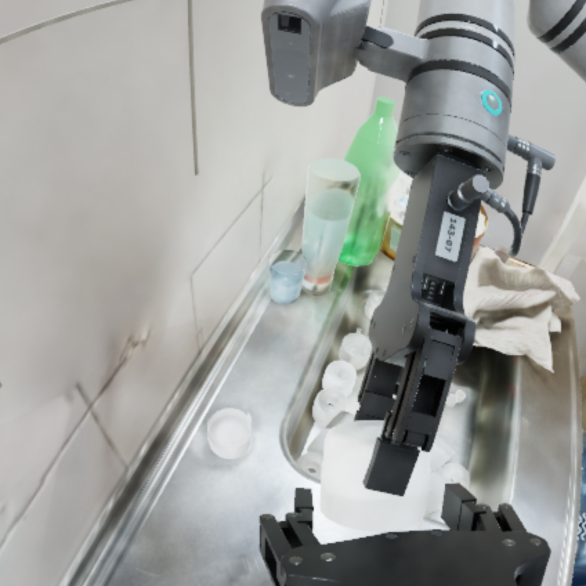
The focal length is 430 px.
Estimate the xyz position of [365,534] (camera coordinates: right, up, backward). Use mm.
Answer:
(89, -275, -443)

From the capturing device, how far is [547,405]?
23.58 inches

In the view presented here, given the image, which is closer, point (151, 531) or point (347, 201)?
point (151, 531)

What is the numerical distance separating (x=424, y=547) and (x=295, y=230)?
0.730m

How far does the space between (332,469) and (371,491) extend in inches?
0.85

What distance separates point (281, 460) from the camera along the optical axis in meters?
0.502

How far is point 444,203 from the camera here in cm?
18.0

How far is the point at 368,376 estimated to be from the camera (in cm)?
22.9

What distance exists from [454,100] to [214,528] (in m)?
0.463

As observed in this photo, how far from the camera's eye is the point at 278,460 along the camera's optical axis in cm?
50.1

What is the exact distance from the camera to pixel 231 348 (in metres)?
0.609

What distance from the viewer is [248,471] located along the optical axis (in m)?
0.487

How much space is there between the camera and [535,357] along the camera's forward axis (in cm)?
63.4

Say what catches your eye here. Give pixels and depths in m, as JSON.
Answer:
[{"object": "cloth", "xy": [498, 300], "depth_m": 0.683}, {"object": "blue plastic cup", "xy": [295, 267], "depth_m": 0.692}, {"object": "white cap", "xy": [238, 429], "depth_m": 0.501}]

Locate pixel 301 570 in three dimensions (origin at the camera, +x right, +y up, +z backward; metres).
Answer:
(0.004, -0.076, -0.103)

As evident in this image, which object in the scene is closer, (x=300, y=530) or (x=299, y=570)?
(x=299, y=570)

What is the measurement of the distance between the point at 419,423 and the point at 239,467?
15.39 inches

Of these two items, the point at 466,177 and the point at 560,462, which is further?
the point at 560,462
